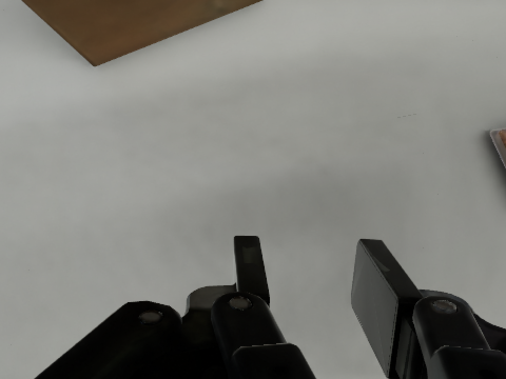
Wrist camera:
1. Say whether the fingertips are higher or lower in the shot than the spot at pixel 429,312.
Higher.
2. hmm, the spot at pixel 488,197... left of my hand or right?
Right.
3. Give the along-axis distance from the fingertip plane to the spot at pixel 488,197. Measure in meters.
0.169 meters.
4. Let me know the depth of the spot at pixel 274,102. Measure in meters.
0.387 meters.
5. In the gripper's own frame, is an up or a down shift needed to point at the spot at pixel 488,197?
Down.
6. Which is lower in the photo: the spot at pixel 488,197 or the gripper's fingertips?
The gripper's fingertips.
